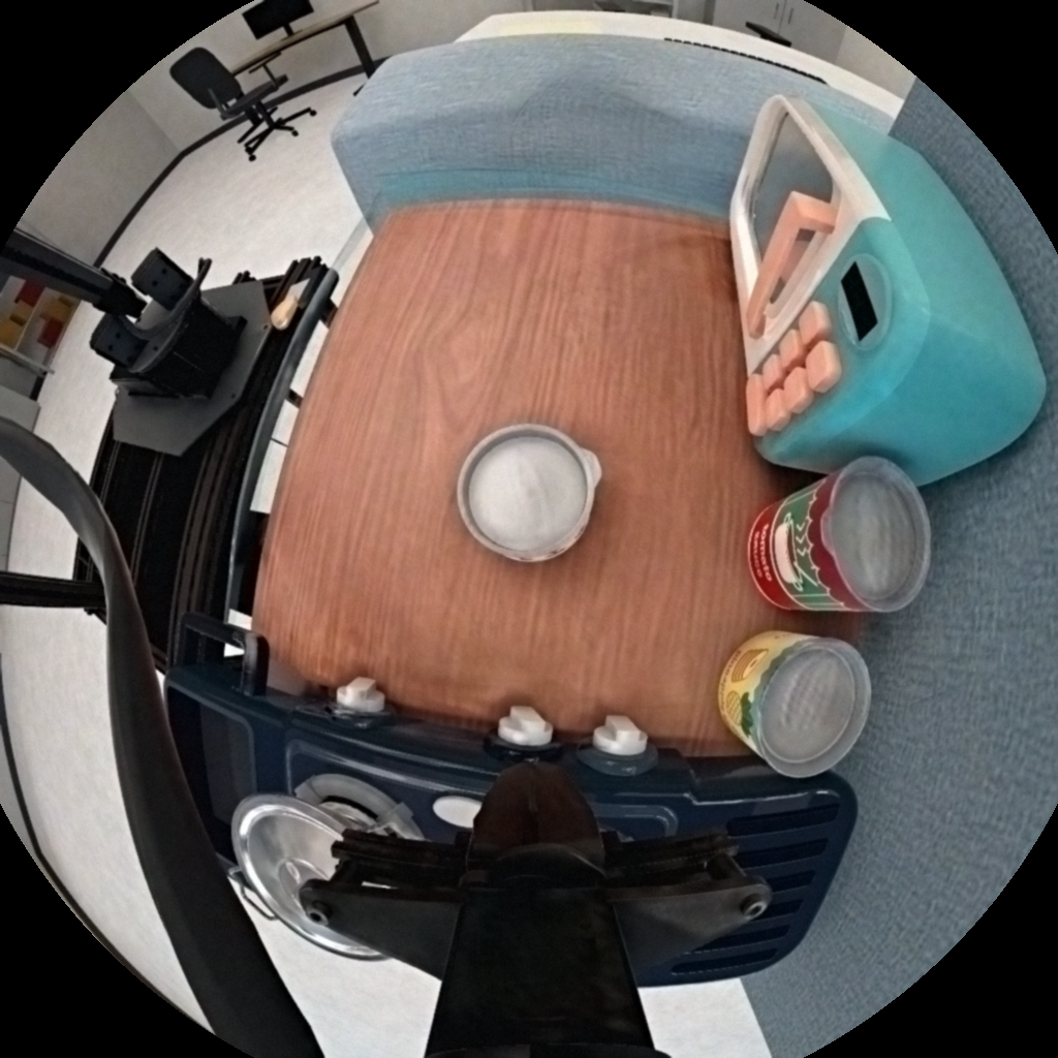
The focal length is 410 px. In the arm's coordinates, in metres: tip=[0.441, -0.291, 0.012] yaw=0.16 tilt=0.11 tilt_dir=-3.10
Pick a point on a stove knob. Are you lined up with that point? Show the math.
Stove knob: pixel (534, 727)
Spot straight below the gripper: (547, 733)
Gap right in the image ≈ -0.006 m
Gap up in the image ≈ 0.005 m
Image right, in the arm's axes = (cos(yaw), sin(yaw)) = (cos(0.16), sin(0.16)) = (0.987, 0.159)
Image up, in the arm's axes = (-sin(yaw), cos(yaw)) = (-0.159, 0.987)
Move = gap right × image right + gap up × image up = -0.006 × (0.987, 0.159) + 0.005 × (-0.159, 0.987) = (-0.007, 0.004) m
Goal = tip + move = (0.441, -0.291) + (-0.007, 0.004) = (0.434, -0.287) m
Length of the move = √((-0.007)² + 0.004²) = 0.008 m
Lined up (within 0.02 m)? 0.008 < 0.02, so yes
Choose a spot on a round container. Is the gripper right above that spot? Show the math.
Round container: pixel (538, 497)
Spot straight below the gripper: (547, 733)
Gap right in the image ≈ -0.004 m
Gap up in the image ≈ 0.117 m
Image right, in the arm's axes = (cos(yaw), sin(yaw)) = (cos(0.16), sin(0.16)) = (0.987, 0.159)
Image up, in the arm's axes = (-sin(yaw), cos(yaw)) = (-0.159, 0.987)
Move = gap right × image right + gap up × image up = -0.004 × (0.987, 0.159) + 0.117 × (-0.159, 0.987) = (-0.023, 0.115) m
Goal = tip + move = (0.441, -0.291) + (-0.023, 0.115) = (0.418, -0.176) m
Length of the move = √((-0.023)² + 0.115²) = 0.117 m
Lined up (within 0.02 m)? 0.117 ≥ 0.02, so no
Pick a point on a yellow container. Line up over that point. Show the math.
Yellow container: pixel (803, 732)
Spot straight below the gripper: (547, 733)
Gap right in the image ≈ 0.122 m
Gap up in the image ≈ -0.002 m
Image right, in the arm's axes = (cos(yaw), sin(yaw)) = (cos(0.16), sin(0.16)) = (0.987, 0.159)
Image up, in the arm's axes = (-sin(yaw), cos(yaw)) = (-0.159, 0.987)
Move = gap right × image right + gap up × image up = 0.122 × (0.987, 0.159) + (-0.002) × (-0.159, 0.987) = (0.121, 0.017) m
Goal = tip + move = (0.441, -0.291) + (0.121, 0.017) = (0.562, -0.274) m
Length of the move = √(0.121² + 0.017²) = 0.122 m
Lined up before the move (within 0.02 m)? 0.122 ≥ 0.02, so no
